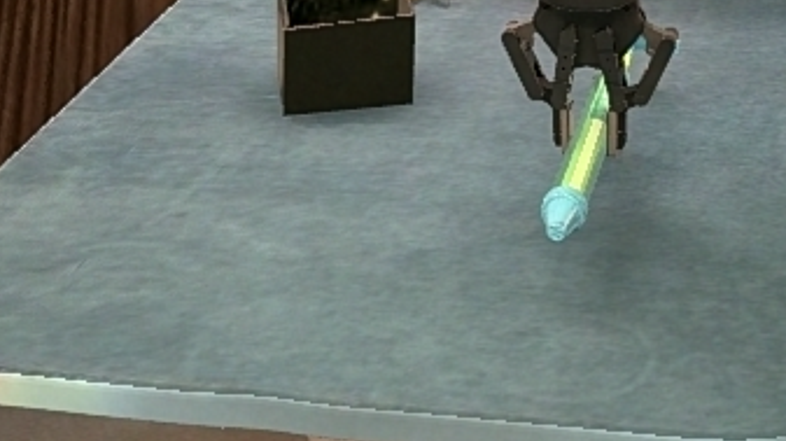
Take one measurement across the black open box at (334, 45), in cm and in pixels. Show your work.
Actual span ≈ 11.9 cm
Opposite edges: (277, 51), (414, 38)
Apparent span = sqrt((414 - 277)^2 + (51 - 38)^2) = 138 px
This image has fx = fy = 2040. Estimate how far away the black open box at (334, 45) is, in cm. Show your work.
Depth = focal length * actual span / apparent span = 2040 * 11.9 / 138 = 175.9 cm
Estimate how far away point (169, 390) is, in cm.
134.6
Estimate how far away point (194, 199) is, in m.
1.62
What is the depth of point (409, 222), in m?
1.56
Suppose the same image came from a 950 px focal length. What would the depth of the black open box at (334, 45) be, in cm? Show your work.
Depth = focal length * actual span / apparent span = 950 * 11.9 / 138 = 81.9 cm
